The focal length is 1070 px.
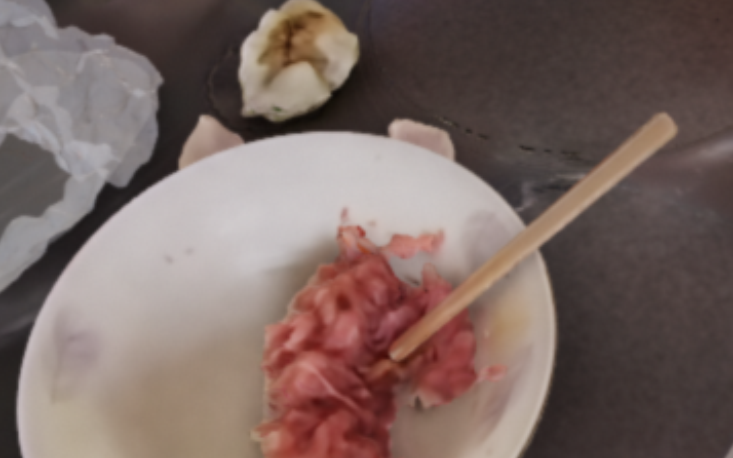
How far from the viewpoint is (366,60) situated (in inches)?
19.97

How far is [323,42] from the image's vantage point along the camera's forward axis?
1.614 feet

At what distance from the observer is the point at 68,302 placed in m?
0.382

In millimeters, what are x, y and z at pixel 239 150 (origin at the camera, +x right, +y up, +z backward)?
(-48, 29, -407)

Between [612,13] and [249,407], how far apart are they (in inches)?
9.90

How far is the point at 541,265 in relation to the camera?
1.149 ft

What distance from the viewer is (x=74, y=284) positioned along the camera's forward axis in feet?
1.265

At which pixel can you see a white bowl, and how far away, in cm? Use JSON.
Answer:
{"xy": [101, 376], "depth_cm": 37.9}

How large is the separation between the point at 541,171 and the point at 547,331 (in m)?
0.127

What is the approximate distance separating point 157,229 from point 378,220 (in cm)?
8.2

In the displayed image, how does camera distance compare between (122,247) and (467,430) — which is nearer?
(467,430)

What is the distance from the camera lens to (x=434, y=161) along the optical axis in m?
0.387

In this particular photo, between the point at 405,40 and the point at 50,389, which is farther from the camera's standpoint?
the point at 405,40

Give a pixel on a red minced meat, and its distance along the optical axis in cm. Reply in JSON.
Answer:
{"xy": [313, 454], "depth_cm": 35.7}

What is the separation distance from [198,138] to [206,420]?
131mm

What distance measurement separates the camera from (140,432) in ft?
1.242

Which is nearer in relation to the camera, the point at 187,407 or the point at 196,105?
the point at 187,407

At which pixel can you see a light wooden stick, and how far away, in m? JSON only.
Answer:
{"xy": [547, 226], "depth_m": 0.349}

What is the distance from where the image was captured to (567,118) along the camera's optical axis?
1.522 ft

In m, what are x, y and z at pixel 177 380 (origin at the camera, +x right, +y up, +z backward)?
(-0.069, -0.056, -0.399)
